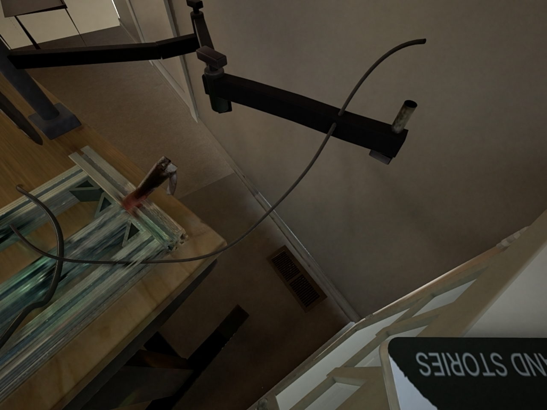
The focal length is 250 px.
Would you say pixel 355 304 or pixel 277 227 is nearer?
pixel 355 304

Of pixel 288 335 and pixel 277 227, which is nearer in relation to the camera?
pixel 288 335

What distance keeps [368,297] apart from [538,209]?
675 mm

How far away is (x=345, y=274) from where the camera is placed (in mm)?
1045

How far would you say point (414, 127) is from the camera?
506mm

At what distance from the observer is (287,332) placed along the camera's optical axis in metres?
1.13

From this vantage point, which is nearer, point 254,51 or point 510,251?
point 510,251

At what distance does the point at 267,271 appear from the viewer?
4.194 feet

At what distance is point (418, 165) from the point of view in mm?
539

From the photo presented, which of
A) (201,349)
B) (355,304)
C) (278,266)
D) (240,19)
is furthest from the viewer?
(278,266)

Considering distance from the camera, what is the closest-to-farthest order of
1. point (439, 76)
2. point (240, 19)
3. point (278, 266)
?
point (439, 76) → point (240, 19) → point (278, 266)

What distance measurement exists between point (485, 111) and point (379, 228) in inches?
15.81

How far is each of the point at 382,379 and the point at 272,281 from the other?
43.01 inches

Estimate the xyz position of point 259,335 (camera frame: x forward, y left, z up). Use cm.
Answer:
(111.6, 6.4, -58.6)

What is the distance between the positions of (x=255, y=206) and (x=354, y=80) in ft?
3.32

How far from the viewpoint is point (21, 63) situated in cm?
44.0

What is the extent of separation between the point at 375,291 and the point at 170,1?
1685 mm

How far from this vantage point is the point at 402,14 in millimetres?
434

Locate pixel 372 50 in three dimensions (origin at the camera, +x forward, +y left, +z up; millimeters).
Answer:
(508, -201, 316)

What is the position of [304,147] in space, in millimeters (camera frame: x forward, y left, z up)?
(870, -108, 202)

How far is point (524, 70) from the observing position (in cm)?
34.1

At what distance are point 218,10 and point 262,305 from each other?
4.086ft

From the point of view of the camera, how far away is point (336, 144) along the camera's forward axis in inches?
28.56
